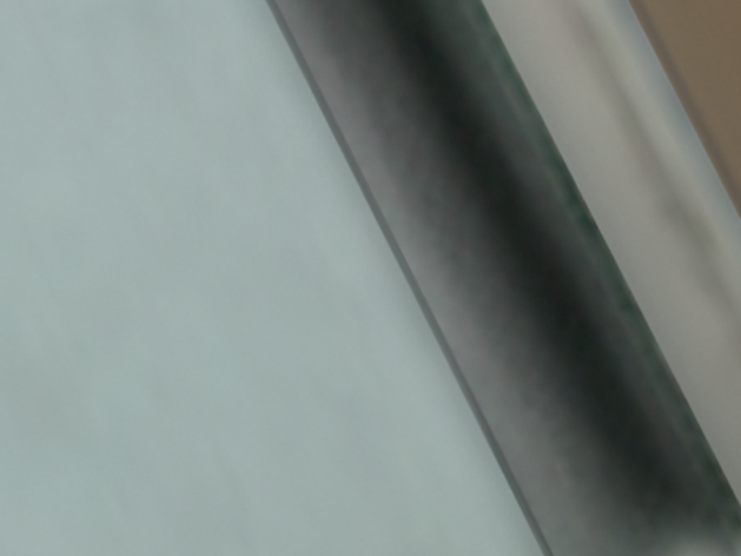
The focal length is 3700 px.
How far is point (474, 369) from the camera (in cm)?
37.4
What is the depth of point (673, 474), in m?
0.371
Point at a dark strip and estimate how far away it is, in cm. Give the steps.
Position in the image: (490, 150)
Edge pixels: (354, 176), (527, 88)
Size in pixels = √((527 - 354)² + (176 - 88)²) = 194 px
Actual size ≈ 2.0 cm
Distance = focal length · actual size / size in pixels = 3700 · 2.0 / 194 = 38.1 cm
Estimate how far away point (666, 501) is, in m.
0.370
